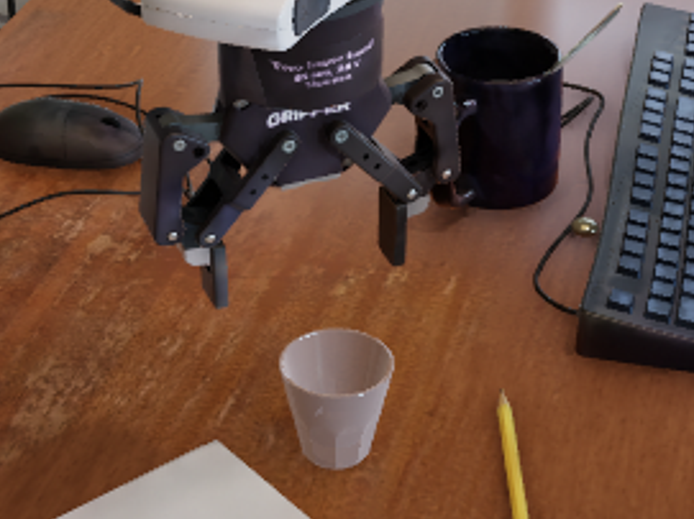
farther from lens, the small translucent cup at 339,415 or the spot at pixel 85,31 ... the spot at pixel 85,31
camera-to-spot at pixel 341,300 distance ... 1.01 metres
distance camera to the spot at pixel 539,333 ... 0.99 metres
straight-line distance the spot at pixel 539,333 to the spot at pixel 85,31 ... 0.51 metres
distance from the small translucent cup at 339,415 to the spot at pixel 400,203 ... 0.12 metres
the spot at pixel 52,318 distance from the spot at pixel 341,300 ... 0.17 metres
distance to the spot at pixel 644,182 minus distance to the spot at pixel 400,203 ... 0.26 metres
